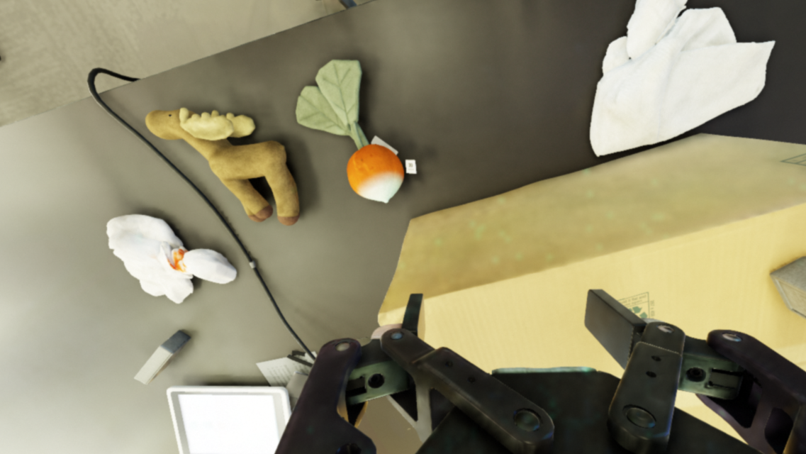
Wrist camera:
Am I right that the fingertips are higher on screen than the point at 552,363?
yep
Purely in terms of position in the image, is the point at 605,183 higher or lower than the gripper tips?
higher
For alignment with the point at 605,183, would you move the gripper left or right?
right
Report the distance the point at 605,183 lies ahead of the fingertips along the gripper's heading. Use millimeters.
about 252 mm
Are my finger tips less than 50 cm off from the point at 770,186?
yep
